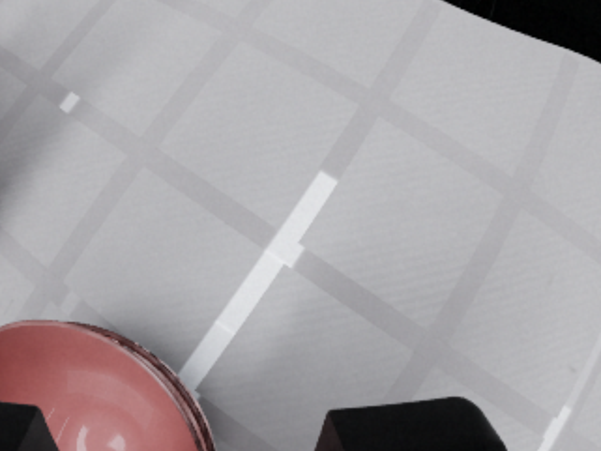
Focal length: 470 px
What depth would a depth sensor at the camera report for the point at [425, 242]?
=> about 9.0 inches
Checking: how far is the point at [322, 408] from my camera right now?
=> about 8.3 inches
If I drew a straight line from the point at [214, 362] to the point at [577, 373], how long would it be?
=> about 7.4 inches
Straight-line distance, the point at [103, 324] to the point at [322, 408]?
=> about 4.5 inches
Need depth of the point at [214, 362] from the camera.
=> about 8.4 inches
